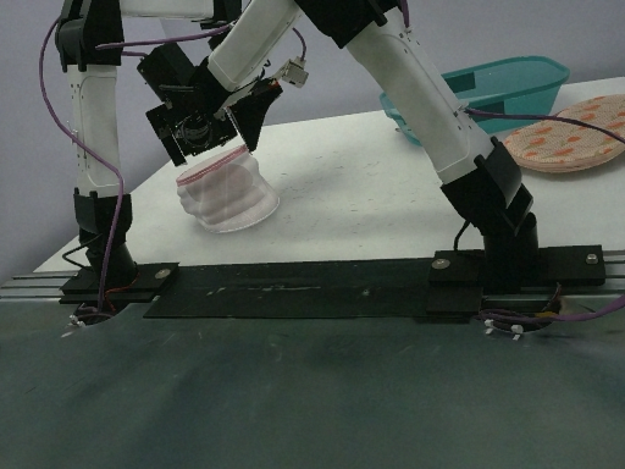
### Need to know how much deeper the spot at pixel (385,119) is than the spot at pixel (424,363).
758 mm.

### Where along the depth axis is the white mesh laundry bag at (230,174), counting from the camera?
1007 mm.

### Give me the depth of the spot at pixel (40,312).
923 mm.

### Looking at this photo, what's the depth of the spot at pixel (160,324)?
805 mm.

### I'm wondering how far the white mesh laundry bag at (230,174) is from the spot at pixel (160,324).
318 mm.

